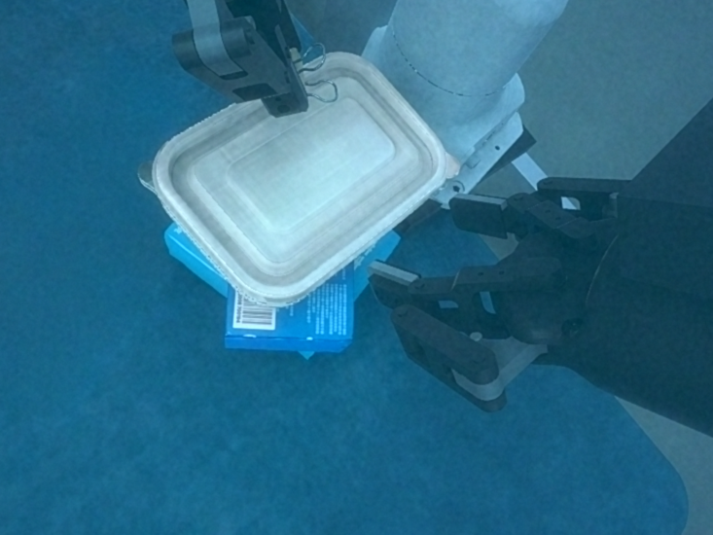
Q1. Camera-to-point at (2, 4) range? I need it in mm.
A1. 492 mm

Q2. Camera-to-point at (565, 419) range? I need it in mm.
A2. 486 mm

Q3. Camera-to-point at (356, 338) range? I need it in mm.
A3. 463 mm

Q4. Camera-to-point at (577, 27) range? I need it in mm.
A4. 1805 mm

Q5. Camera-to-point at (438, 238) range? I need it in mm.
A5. 522 mm

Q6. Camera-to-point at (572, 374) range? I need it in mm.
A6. 506 mm

